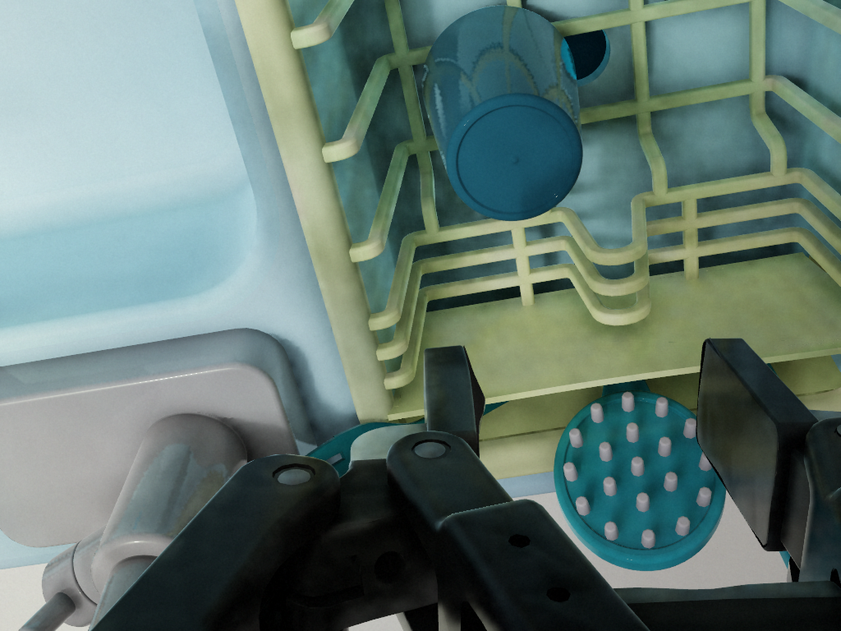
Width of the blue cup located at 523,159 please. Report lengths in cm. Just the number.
3.5

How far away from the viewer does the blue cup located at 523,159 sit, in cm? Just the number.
20.4

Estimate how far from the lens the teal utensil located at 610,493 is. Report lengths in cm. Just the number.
21.7

